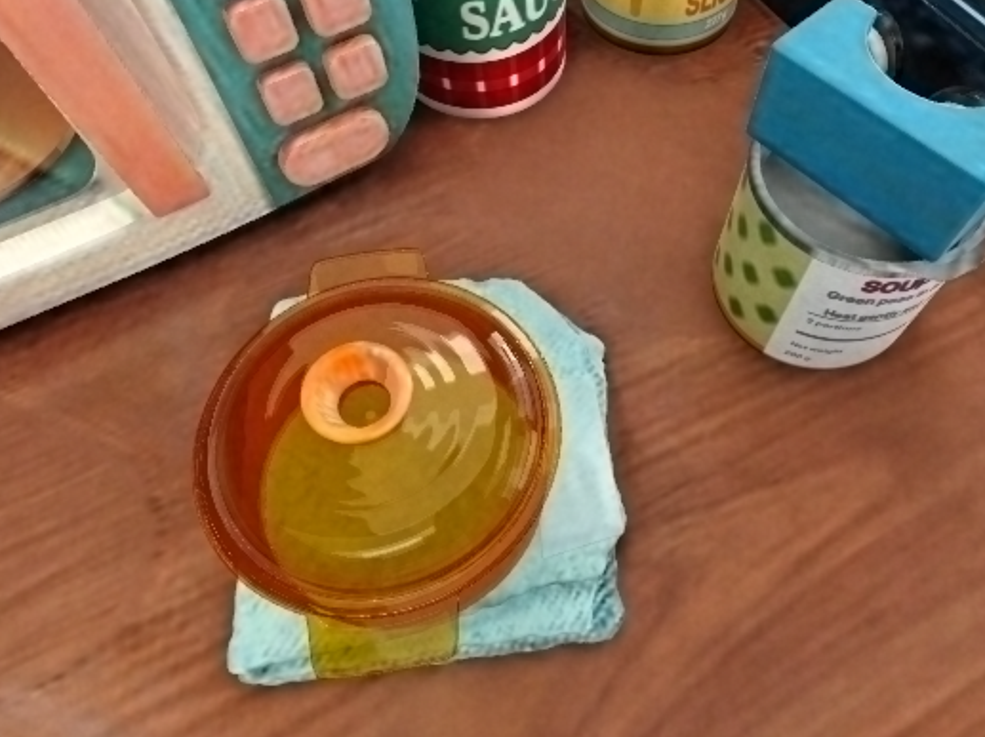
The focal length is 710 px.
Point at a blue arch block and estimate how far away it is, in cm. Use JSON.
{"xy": [938, 174], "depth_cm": 16.2}
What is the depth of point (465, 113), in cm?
27.8
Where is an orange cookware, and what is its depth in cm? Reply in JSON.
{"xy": [399, 494], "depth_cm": 15.5}
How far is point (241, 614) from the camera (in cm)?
19.0
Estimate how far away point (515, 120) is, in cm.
28.0
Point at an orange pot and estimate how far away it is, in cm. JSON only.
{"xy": [439, 631], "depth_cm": 15.4}
